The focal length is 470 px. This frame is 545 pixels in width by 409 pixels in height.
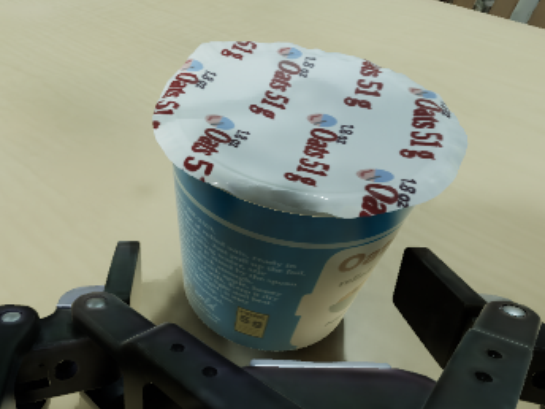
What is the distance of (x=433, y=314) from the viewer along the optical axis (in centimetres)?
14.4

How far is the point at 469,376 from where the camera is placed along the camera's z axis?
89mm

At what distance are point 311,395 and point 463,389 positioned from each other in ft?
0.083

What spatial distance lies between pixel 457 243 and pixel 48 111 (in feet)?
0.817

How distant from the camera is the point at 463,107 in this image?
0.363 m

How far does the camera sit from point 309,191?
127mm

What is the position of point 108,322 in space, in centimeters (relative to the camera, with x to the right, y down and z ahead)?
(-3.6, 2.6, 9.7)

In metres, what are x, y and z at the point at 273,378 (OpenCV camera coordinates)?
(0.000, 0.034, 0.091)

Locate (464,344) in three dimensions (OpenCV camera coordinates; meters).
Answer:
(0.036, 0.028, 0.099)

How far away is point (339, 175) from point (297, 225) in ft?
0.063

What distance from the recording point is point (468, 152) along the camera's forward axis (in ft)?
1.043

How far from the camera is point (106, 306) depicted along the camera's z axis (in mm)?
102

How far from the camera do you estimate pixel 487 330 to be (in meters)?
0.113

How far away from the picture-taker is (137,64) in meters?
0.355

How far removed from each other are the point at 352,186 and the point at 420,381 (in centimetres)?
5.4

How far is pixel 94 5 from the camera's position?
0.431m

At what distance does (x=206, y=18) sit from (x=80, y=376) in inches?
15.34
